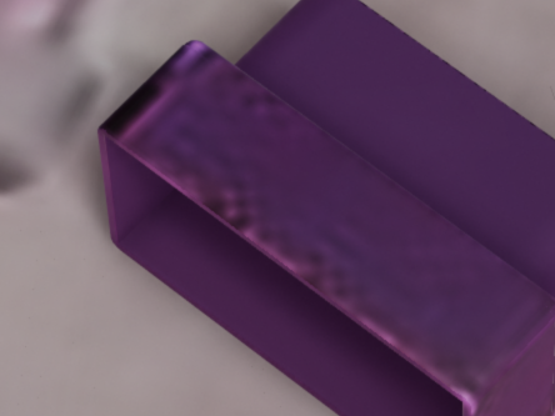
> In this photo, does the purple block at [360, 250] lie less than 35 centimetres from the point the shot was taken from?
No.
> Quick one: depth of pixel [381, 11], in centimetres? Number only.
63.6
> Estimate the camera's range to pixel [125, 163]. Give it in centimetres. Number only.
60.2
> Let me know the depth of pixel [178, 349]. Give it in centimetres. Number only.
61.1
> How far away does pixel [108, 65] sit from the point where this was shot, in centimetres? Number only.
63.3
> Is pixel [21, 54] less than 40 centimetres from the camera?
No.
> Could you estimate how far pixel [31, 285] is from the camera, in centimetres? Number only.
61.6
